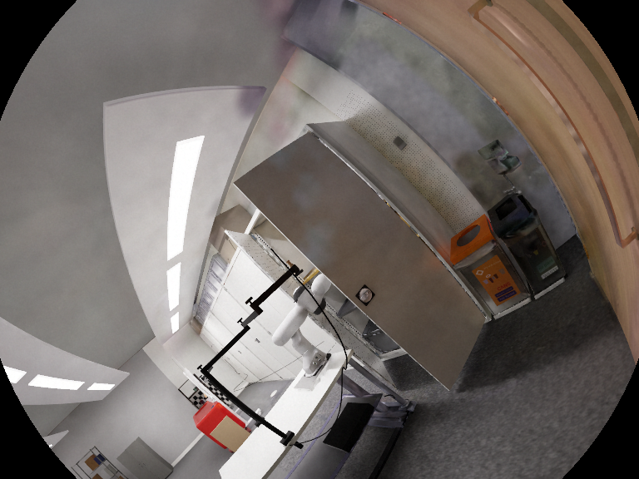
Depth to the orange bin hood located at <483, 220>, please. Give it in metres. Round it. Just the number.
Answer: 1.3
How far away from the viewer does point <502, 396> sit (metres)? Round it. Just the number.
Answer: 0.8
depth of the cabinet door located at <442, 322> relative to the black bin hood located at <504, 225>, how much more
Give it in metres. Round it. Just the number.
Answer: 0.2
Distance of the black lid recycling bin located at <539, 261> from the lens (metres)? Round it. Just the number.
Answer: 1.0
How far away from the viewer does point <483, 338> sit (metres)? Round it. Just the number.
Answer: 1.3
